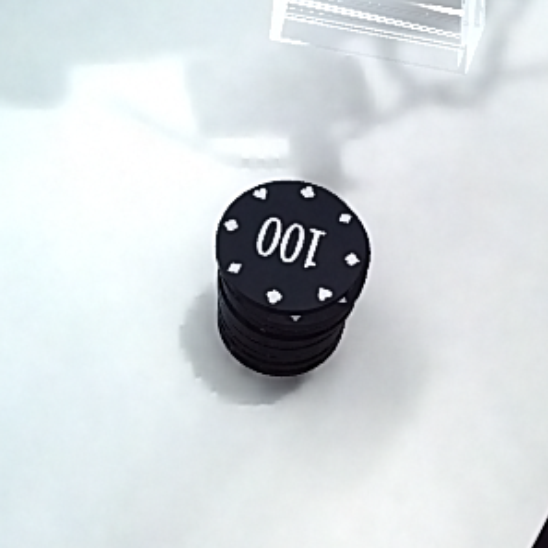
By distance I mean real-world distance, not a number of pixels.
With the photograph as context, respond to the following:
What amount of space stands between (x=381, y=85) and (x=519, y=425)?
0.131 m

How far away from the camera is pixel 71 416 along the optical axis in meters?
0.262

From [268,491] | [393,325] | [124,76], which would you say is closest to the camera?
[268,491]

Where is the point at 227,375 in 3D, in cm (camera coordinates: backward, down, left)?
(-27.1, 2.9, 1.3)

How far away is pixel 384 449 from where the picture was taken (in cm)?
26.3

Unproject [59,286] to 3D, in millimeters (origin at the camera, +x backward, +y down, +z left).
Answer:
(-280, 3, 63)

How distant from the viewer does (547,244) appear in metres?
0.299

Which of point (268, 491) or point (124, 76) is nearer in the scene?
point (268, 491)

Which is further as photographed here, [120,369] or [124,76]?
[124,76]

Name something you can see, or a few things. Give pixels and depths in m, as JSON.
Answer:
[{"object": "black chip", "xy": [305, 257], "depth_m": 0.232}]

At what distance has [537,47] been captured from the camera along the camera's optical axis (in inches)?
13.45

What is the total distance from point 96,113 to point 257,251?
0.108m

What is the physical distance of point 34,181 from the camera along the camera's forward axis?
0.297 meters

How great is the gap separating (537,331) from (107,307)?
13.2 centimetres

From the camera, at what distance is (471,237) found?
0.979 feet

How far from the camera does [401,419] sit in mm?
268

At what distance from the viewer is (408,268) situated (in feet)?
0.956

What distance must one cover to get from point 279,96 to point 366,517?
0.147 m
